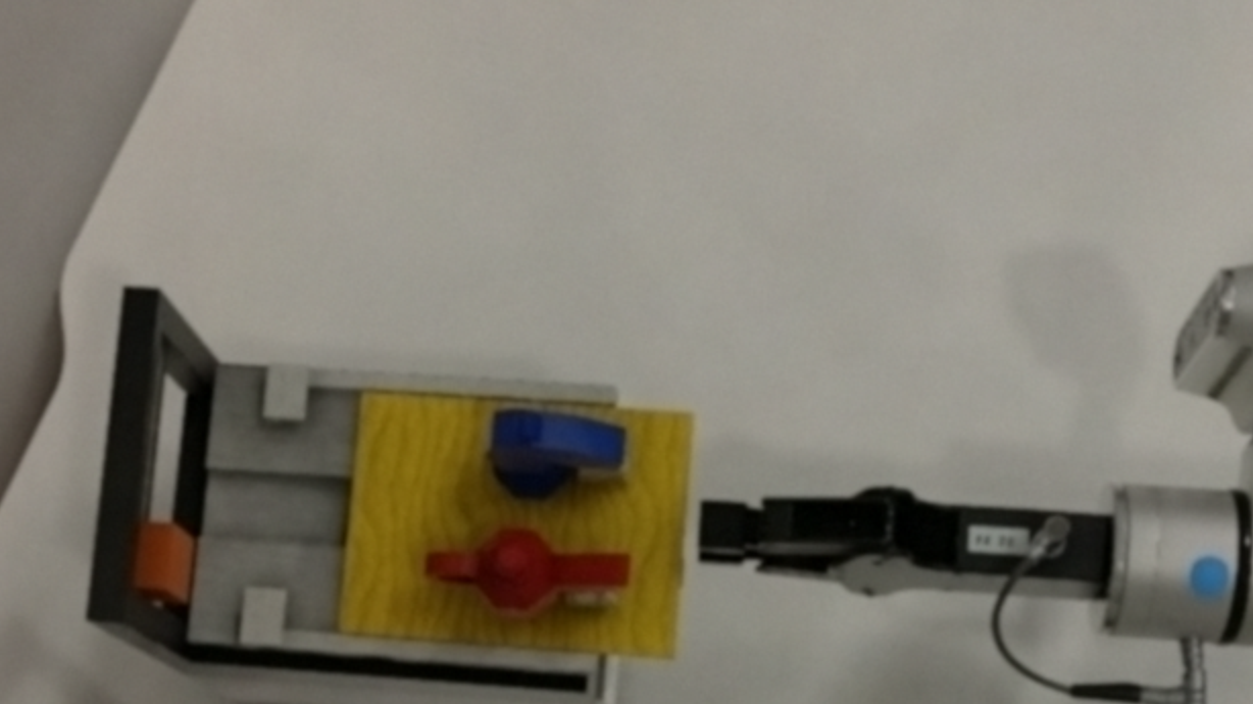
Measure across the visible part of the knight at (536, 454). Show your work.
Actual size ≈ 5.1 cm
Edges: (485, 450), (624, 463)
Size in the image = √((624 - 485)² + (463 - 450)²) = 140 px
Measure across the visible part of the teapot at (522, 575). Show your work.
Actual size ≈ 6.5 cm
Edges: (428, 553), (597, 593)
Size in the image = √((597 - 428)² + (593 - 553)²) = 174 px
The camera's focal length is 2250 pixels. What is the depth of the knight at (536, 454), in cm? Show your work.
Distance = focal length × actual size / size in the image = 2250 × 5.1 / 140 = 82.0 cm
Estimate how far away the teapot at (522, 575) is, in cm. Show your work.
Distance = focal length × actual size / size in the image = 2250 × 6.5 / 174 = 84.1 cm
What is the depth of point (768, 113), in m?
1.059
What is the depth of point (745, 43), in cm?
106.5
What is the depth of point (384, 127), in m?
1.084
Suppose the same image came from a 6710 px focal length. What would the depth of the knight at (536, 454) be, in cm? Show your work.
Distance = focal length × actual size / size in the image = 6710 × 5.1 / 140 = 244.4 cm
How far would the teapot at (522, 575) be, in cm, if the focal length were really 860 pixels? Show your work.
Distance = focal length × actual size / size in the image = 860 × 6.5 / 174 = 32.1 cm
